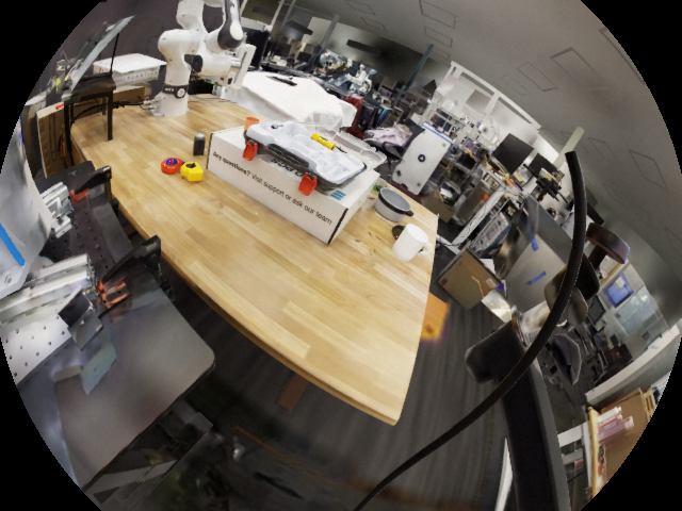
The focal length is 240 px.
The camera is separated from the dark stand @ column 109, row 117 by 0.432 m.
The camera is separated from the compartment tray @ column 298, row 138 by 0.587 m.
The camera is separated from the spot at column 404, row 377 by 0.403 m.
The camera is separated from the clear plastic case @ column 338, row 137 by 0.824 m.
The camera is separated from the white mug @ column 407, row 237 by 0.625 m.
The camera is separated from the grey pot @ column 390, row 199 by 0.861 m.
The camera's distance to the spot at column 382, row 246 is greater than its distance to the spot at column 191, row 256 by 0.277 m.
